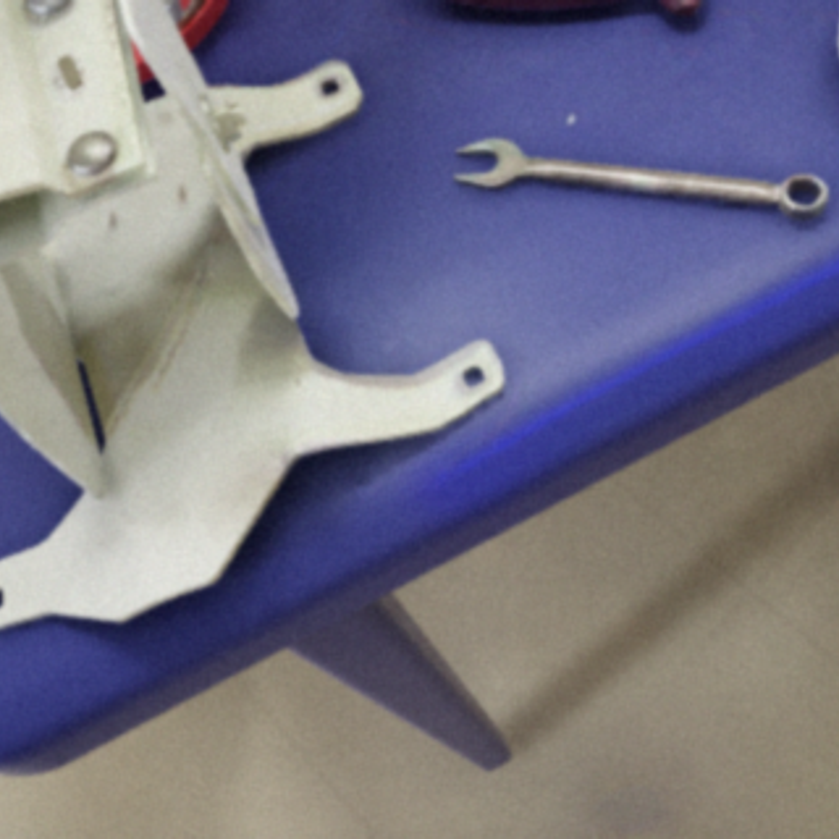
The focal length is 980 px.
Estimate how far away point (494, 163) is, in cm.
35.3
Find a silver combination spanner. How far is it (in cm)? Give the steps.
Location: (761, 195)
Endpoints: (497, 165), (828, 196)
Size in the image = sqrt((828 - 497)**2 + (196 - 165)**2) = 332 px
Actual size ~ 11.4 cm
Distance from the camera = focal length * actual size / size in the image = 980 * 11.4 / 332 = 33.7 cm
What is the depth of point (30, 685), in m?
0.287
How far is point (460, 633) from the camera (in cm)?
100.3
